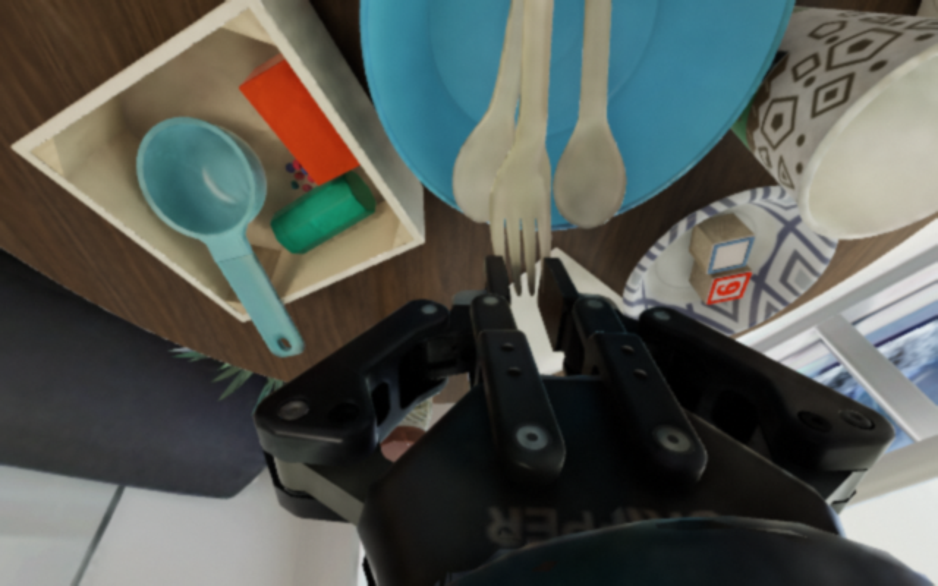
[INFO] the wooden spoon @ column 600, row 163 depth from viewpoint (inches): 8.9
[INFO] the wooden block @ column 714, row 233 depth from viewpoint (inches): 12.1
[INFO] the green block @ column 348, row 188 depth from viewpoint (inches): 9.7
[INFO] the teal scoop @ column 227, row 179 depth from viewpoint (inches): 9.8
[INFO] the teal scoop vertical alignment error from the gripper axis, hand camera (inches; use signs: + is down): -0.6
[INFO] TCP vertical move in camera frame for the green block @ column 348, row 188: up
[INFO] the green block @ column 348, row 188 lateral offset from jaws (inches; count left as positive): 3.5
